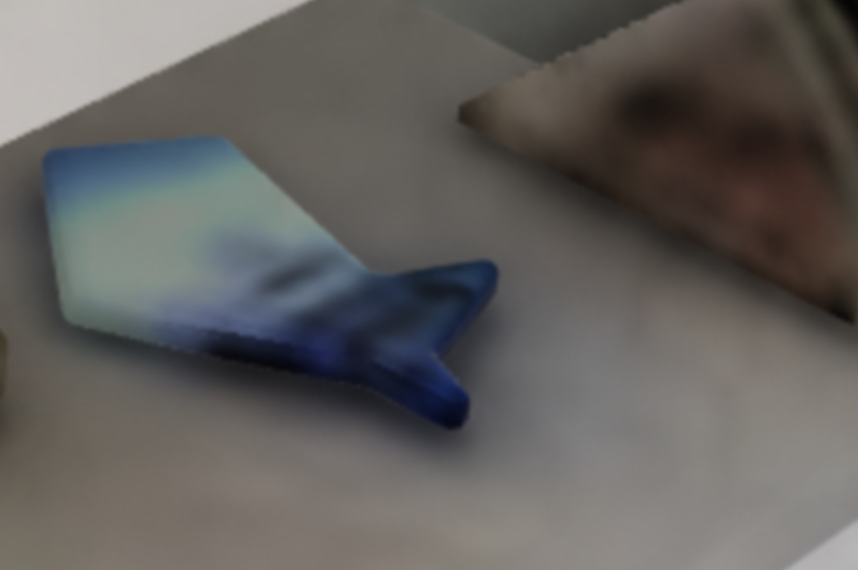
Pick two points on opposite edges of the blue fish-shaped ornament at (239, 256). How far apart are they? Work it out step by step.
Physical size ≈ 8.7 cm
Edge pixels: (46, 202), (472, 322)
Size in the image = √((472 − 46)² + (322 − 202)²) = 443 px
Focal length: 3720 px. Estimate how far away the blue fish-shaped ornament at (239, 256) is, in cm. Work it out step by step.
Depth = focal length × physical size / size in the image = 3720 × 8.7 / 443 = 73.1 cm
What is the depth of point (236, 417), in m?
0.69
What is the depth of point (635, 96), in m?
0.74
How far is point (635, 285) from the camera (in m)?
0.73
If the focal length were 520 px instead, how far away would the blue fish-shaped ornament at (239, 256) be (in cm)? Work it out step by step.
Depth = focal length × physical size / size in the image = 520 × 8.7 / 443 = 10.2 cm
